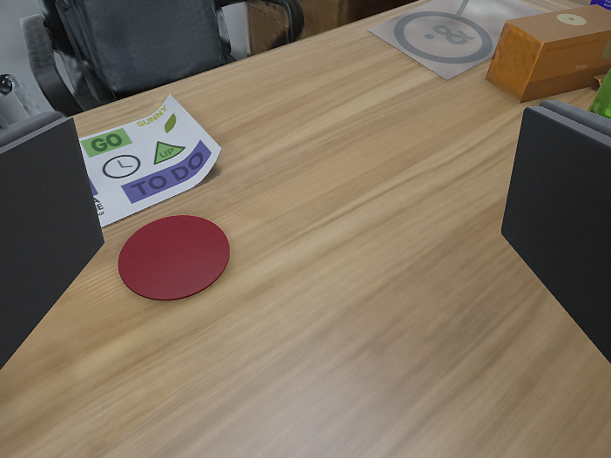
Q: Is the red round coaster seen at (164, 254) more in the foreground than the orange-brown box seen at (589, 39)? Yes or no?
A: yes
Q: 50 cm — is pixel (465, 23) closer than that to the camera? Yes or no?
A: no
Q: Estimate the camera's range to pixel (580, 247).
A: 7.1 cm
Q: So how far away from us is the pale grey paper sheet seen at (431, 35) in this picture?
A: 66.5 cm
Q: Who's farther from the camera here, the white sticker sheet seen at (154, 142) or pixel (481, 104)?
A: pixel (481, 104)
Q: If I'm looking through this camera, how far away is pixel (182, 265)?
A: 36.1 cm
